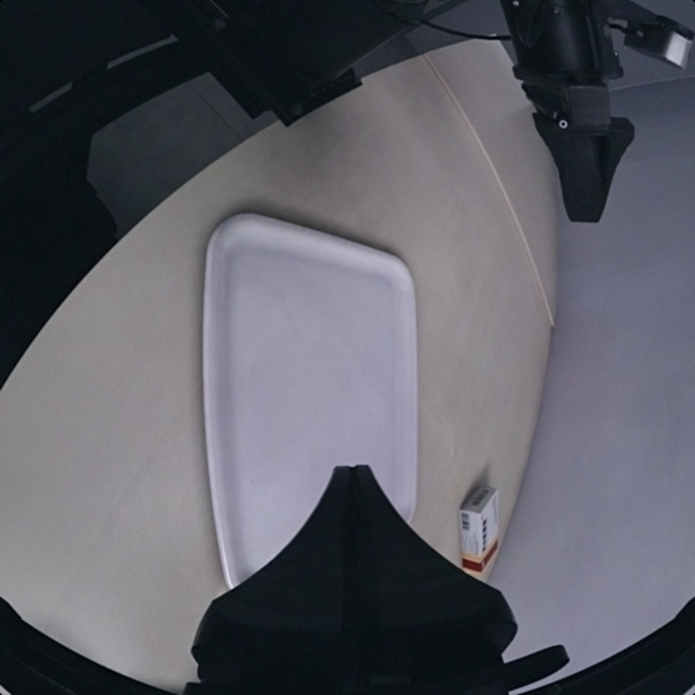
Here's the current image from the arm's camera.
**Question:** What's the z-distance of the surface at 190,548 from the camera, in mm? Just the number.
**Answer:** 166

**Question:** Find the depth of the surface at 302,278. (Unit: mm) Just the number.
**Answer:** 234

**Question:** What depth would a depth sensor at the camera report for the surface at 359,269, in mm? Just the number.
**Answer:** 274

